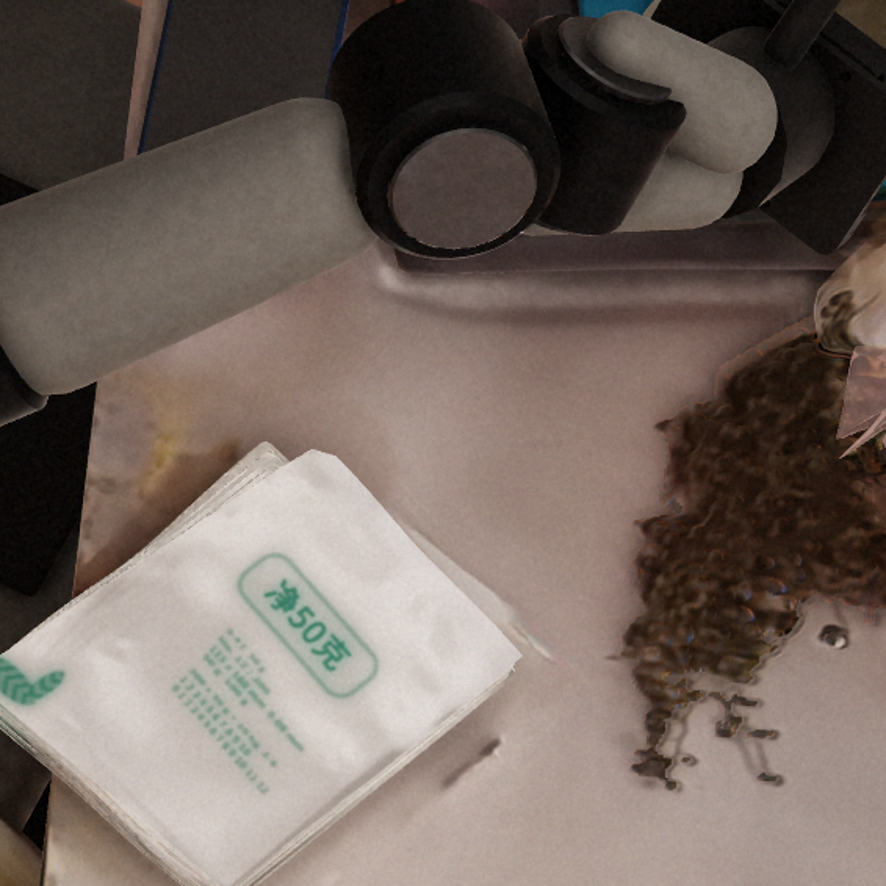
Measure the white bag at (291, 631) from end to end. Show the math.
Physical span ~ 15.4 cm
Edge pixels: (98, 784), (409, 539)
Span in the image = sqrt((409 - 98)**2 + (784 - 539)**2) = 396 px
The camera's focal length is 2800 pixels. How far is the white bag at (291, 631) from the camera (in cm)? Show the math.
Depth = focal length * physical span / span in the image = 2800 * 15.4 / 396 = 108.9 cm
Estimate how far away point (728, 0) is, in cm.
98.7
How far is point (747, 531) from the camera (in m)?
1.157
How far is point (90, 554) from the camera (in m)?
1.138
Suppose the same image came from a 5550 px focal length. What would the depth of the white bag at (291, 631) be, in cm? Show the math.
Depth = focal length * physical span / span in the image = 5550 * 15.4 / 396 = 215.8 cm
